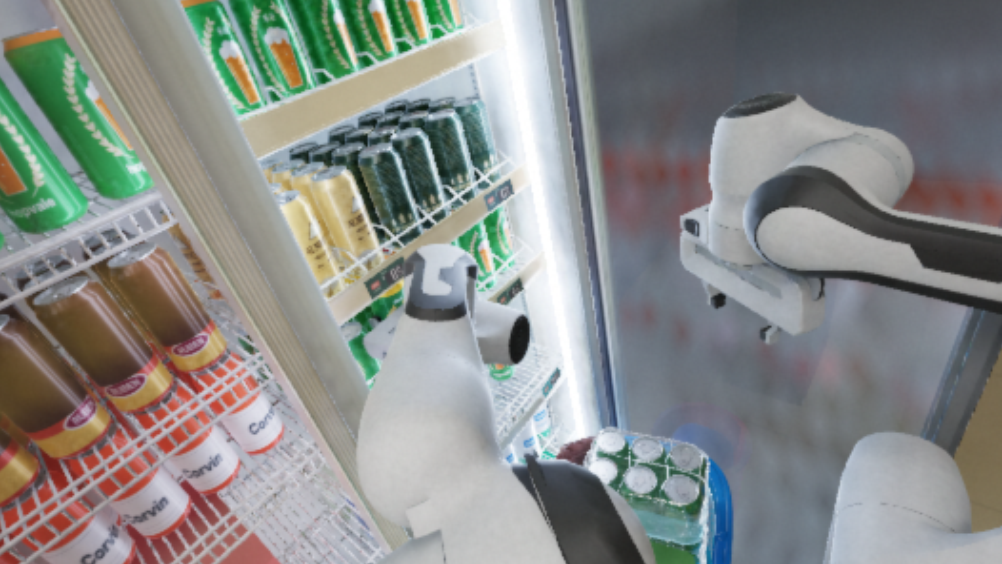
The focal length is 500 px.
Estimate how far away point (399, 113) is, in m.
0.974
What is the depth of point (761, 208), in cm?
45.0
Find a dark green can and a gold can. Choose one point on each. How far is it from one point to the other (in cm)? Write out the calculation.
Dark green can: at (406, 143), depth ≈ 79.9 cm
Gold can: at (336, 191), depth ≈ 72.0 cm
Difference across the image ≈ 12.9 cm
Depth difference = 79.9 - 72.0 = 7.9 cm
Total distance = √(difference across the image² + depth difference²) = √(12.9² + 7.9²) = 15.1 cm
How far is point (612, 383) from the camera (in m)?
1.177
